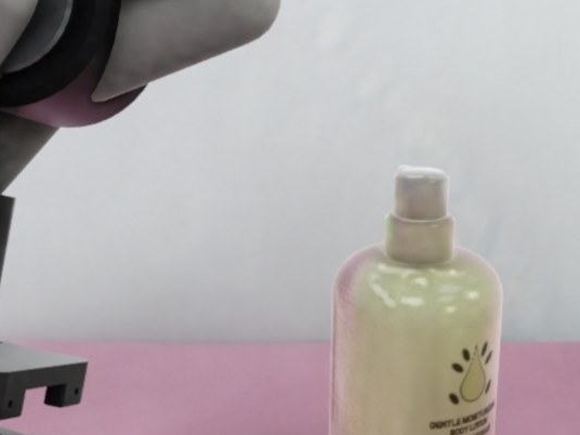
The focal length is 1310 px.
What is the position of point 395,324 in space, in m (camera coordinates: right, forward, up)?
(0.047, 0.578, -0.047)

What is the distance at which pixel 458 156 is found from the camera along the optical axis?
2.733 ft

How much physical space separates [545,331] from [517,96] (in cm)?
16.1

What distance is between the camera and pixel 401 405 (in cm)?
58.8

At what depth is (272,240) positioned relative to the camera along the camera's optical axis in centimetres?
85.4

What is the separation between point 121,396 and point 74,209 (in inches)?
5.43

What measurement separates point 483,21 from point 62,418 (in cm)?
34.8

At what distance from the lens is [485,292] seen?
58.8 cm

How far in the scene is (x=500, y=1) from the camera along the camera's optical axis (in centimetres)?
80.4

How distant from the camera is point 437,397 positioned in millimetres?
587

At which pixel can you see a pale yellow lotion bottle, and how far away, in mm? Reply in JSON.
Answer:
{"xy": [414, 407], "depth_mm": 587}

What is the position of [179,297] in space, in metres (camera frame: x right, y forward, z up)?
(-0.073, 0.867, -0.052)

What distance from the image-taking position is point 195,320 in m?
0.872

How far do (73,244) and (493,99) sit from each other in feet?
0.941

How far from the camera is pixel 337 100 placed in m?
0.826
